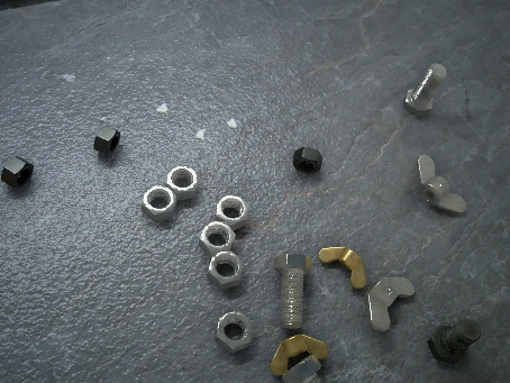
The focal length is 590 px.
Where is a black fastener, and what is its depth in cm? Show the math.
Pixel: (23, 167)
Edges: (9, 185), (25, 159)
Apparent span = √((25 − 9)² + (185 − 159)²) = 31 px
True span ≈ 2.2 cm
Distance = focal length × true span ÷ apparent span = 590 × 2.2 ÷ 31 = 41.9 cm
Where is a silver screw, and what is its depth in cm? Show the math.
Pixel: (291, 304)
Edges: (292, 254), (292, 328)
Apparent span = 328 − 254 = 74 px
True span ≈ 5.1 cm
Distance = focal length × true span ÷ apparent span = 590 × 5.1 ÷ 74 = 40.7 cm
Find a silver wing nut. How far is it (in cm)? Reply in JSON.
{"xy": [394, 285], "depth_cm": 43.4}
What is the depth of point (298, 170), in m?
0.48
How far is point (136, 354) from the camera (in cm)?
39.5
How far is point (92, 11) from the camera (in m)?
0.55
